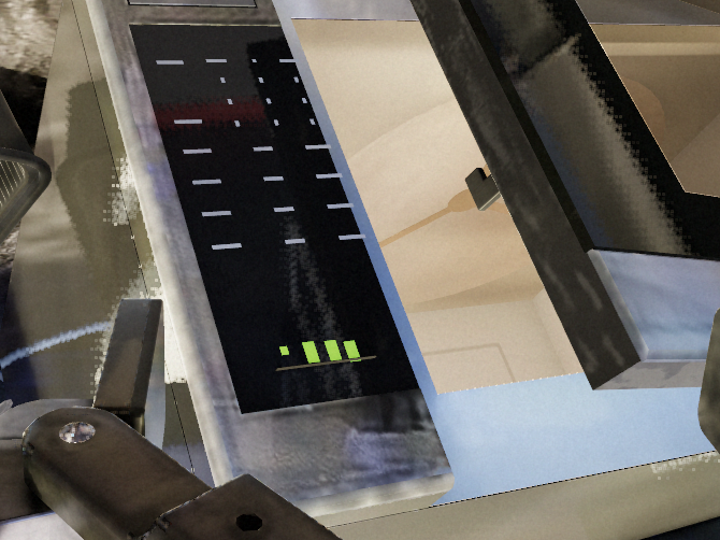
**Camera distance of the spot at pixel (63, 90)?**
roughly 57.0cm

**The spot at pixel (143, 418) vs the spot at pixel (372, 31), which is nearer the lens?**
the spot at pixel (143, 418)

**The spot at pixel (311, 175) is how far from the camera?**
roughly 49.4cm

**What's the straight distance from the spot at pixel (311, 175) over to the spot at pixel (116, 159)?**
roughly 9.5cm

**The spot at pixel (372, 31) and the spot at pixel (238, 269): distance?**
roughly 24.1cm

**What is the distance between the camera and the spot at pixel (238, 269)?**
roughly 44.8cm

